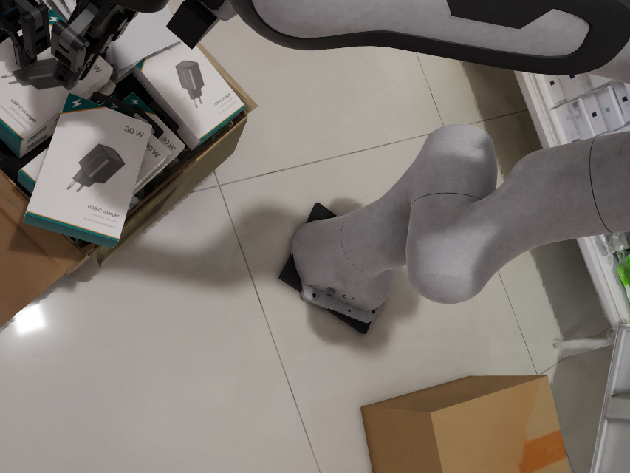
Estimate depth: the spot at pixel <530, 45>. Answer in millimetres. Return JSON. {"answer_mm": 349}
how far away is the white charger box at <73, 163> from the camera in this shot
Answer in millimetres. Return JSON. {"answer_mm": 598}
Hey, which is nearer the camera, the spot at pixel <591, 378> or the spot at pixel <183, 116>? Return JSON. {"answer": "spot at pixel <183, 116>"}
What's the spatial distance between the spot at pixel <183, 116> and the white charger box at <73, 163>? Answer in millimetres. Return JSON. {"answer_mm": 202}
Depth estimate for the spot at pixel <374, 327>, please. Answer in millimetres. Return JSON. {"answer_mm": 1083}
